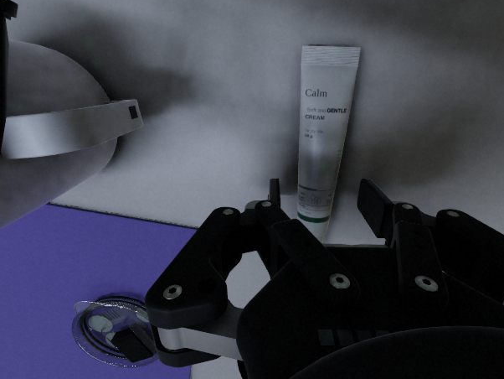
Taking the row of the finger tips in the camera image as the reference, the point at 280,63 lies above it.
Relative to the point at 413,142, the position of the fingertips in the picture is lower.
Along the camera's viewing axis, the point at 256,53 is 0.149m out.
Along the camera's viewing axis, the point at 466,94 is 0.156m out.
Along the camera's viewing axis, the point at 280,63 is 0.151m out.
